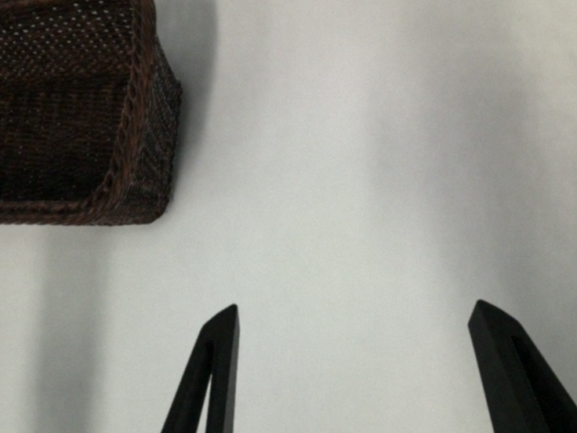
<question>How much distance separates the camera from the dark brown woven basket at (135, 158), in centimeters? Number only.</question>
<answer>32.9</answer>
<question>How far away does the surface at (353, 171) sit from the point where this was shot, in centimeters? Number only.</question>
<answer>38.1</answer>
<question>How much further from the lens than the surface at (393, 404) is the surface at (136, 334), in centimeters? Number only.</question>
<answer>7.7</answer>
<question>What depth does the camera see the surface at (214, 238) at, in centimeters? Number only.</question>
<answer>40.6</answer>
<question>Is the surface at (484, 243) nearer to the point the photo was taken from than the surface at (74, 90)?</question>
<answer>Yes.</answer>
